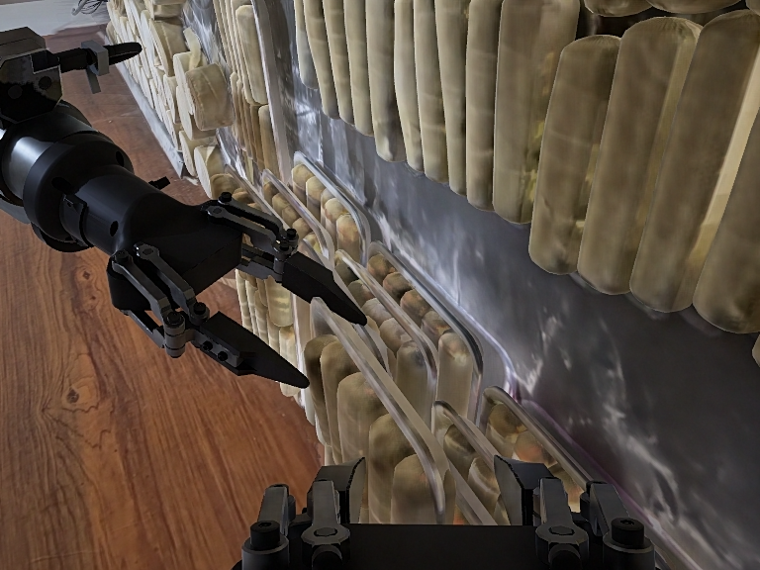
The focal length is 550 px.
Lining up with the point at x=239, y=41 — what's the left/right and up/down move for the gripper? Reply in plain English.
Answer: 164 mm to the left and 303 mm up in the end effector's frame.
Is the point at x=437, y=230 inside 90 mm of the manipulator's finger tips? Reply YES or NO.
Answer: NO
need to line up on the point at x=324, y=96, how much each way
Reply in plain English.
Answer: I'd say 70 mm to the left and 212 mm up.
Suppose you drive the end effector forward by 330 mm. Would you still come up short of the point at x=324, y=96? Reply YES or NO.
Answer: NO
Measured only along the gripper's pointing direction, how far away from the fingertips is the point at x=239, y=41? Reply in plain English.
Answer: Around 257 mm to go.
